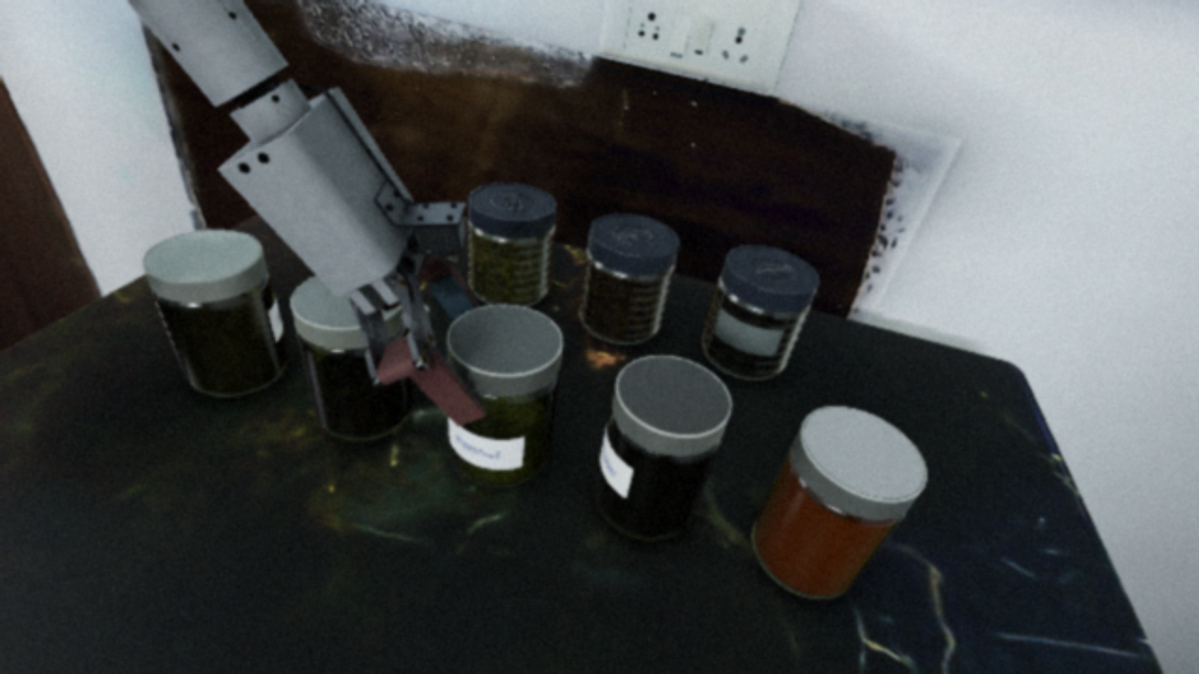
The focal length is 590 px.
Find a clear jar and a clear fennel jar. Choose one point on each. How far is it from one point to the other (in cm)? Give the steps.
Clear jar: pixel (602, 311), depth ≈ 58.1 cm
Clear fennel jar: pixel (510, 439), depth ≈ 39.6 cm
Offset across the image ≈ 11.3 cm
Depth offset = 58.1 − 39.6 = 18.5 cm
Total distance = √(offset across the image² + depth offset²) = √(11.3² + 18.5²) = 21.7 cm
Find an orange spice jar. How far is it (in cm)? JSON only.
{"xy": [838, 551], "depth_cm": 36.4}
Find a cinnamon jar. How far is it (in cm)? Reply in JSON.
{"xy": [238, 354], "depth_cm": 45.5}
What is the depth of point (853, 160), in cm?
74.3
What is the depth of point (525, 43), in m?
0.781
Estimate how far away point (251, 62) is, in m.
0.269
